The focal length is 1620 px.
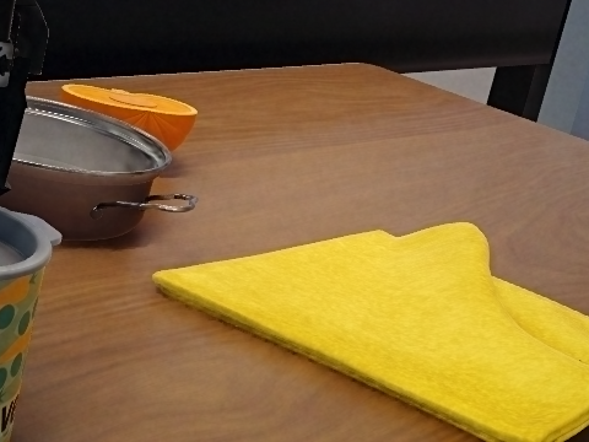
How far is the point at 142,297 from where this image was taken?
558 mm

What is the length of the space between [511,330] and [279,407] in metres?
0.109

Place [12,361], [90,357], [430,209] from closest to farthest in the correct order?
[12,361]
[90,357]
[430,209]

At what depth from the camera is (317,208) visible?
72.3 centimetres

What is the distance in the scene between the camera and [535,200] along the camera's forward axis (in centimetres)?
83.9

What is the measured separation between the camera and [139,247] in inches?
23.99

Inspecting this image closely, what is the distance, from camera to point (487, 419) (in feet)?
1.663

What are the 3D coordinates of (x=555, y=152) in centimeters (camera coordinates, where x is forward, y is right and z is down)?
(97.3, 15.7, -4.1)

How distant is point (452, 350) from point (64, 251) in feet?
0.473

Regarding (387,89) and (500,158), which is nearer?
(500,158)

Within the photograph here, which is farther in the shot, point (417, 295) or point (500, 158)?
point (500, 158)

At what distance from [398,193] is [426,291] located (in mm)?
192

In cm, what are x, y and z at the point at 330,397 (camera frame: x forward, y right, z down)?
(51.1, 1.1, 5.6)

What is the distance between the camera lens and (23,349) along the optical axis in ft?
1.332

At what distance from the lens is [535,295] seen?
656mm

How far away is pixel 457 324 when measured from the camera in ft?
1.864

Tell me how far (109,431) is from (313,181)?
33.3 centimetres
